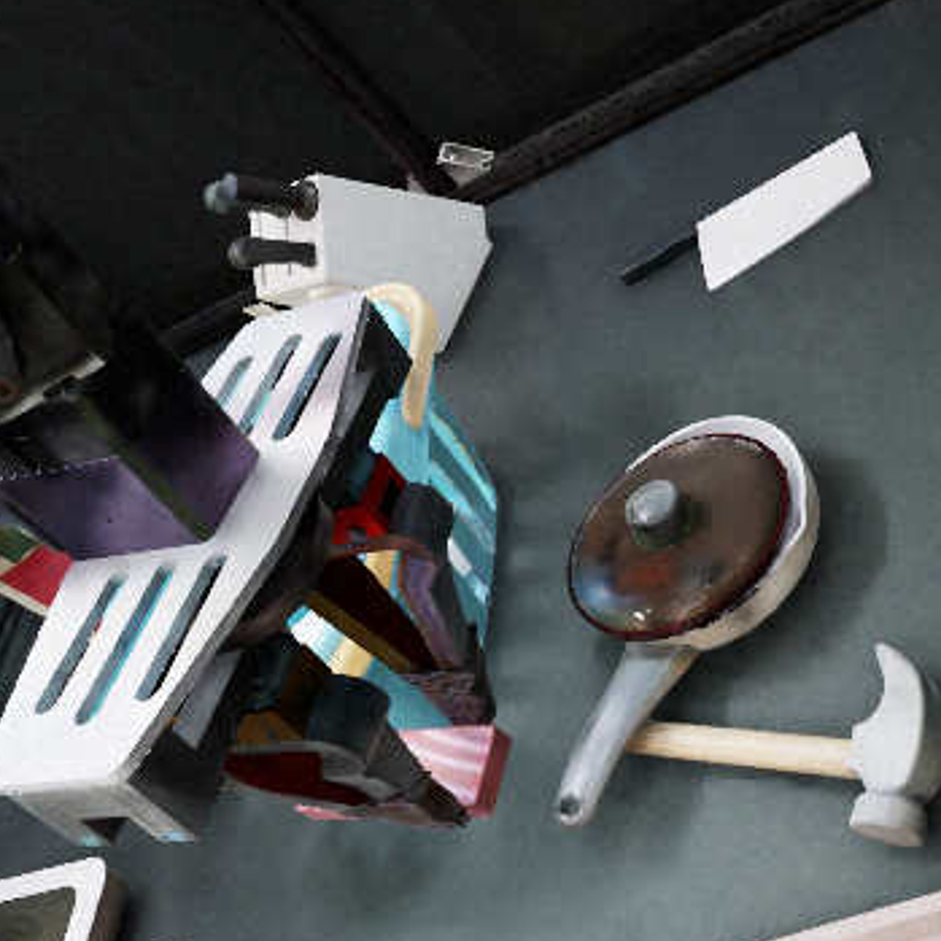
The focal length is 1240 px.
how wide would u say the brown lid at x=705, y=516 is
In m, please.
0.112m
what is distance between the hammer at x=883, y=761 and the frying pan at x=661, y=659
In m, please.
0.120m
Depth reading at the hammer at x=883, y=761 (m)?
0.456m
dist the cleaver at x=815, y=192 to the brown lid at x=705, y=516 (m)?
0.238m
